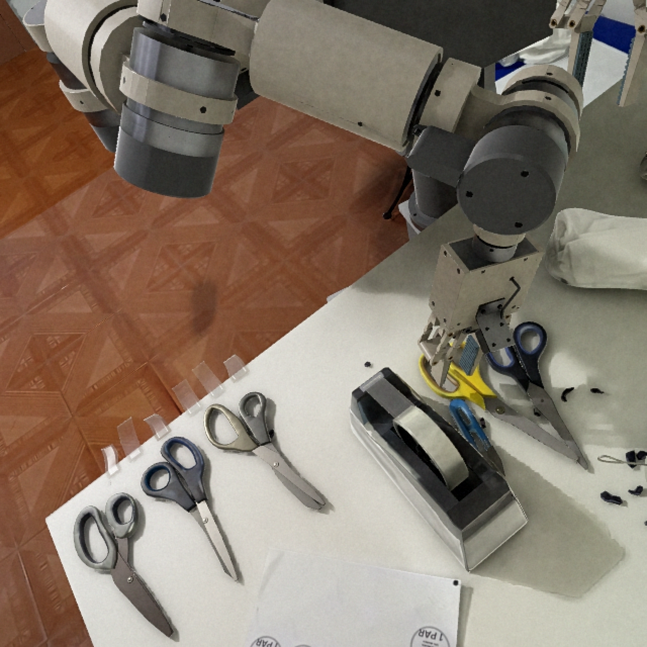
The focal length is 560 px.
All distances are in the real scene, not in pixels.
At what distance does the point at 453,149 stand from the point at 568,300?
0.437 m

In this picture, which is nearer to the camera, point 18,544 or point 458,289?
point 458,289

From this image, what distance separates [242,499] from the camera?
0.659m

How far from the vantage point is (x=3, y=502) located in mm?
1772

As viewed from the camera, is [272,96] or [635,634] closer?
[272,96]

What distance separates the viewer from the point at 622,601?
1.688 ft

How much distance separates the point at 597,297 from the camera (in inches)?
27.38

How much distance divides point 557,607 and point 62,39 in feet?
2.255

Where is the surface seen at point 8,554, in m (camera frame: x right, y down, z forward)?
(-0.940, 0.689, 1.666)

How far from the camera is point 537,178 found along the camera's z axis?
0.310 metres

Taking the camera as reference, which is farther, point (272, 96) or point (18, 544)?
point (18, 544)

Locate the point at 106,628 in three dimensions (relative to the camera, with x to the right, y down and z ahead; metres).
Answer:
(-0.238, 0.335, 0.614)

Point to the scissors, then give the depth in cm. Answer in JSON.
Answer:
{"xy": [201, 507], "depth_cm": 65.8}

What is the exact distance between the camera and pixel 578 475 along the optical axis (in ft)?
1.917

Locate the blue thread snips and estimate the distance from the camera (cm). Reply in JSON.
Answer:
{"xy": [480, 433], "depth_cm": 62.9}

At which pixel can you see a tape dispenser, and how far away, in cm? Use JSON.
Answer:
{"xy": [398, 446], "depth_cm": 57.3}

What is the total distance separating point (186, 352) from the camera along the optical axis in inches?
76.27

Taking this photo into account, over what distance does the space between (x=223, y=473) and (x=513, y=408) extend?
0.353 meters

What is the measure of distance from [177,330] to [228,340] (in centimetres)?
21.9

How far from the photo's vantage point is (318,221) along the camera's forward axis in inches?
84.30
